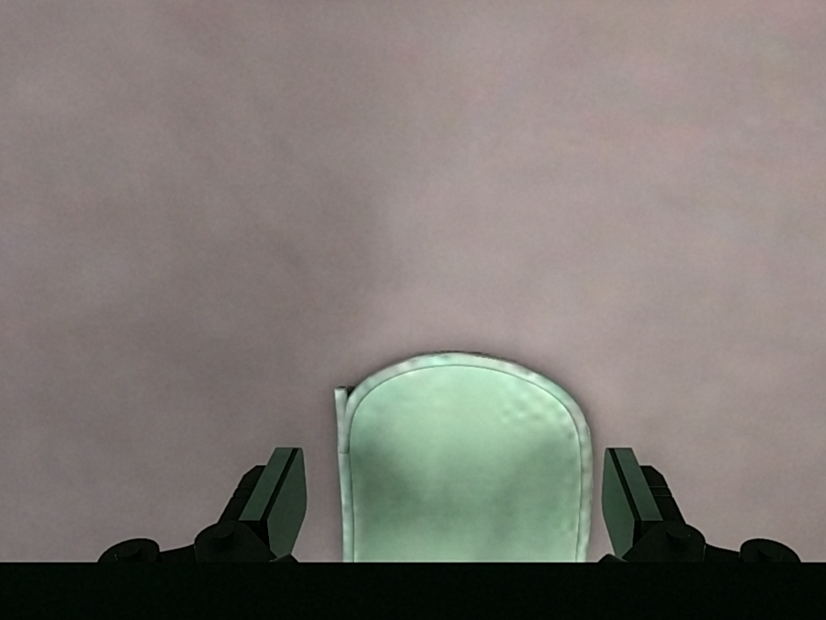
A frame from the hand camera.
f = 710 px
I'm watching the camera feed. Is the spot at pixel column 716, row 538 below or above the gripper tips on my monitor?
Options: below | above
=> below
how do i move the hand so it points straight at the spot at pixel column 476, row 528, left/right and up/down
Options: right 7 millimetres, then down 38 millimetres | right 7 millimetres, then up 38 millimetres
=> right 7 millimetres, then down 38 millimetres
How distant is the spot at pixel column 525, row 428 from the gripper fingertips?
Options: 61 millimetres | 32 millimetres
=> 32 millimetres
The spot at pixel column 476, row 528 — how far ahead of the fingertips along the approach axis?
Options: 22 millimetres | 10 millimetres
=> 22 millimetres
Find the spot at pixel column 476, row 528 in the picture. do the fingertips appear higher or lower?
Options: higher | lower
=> higher
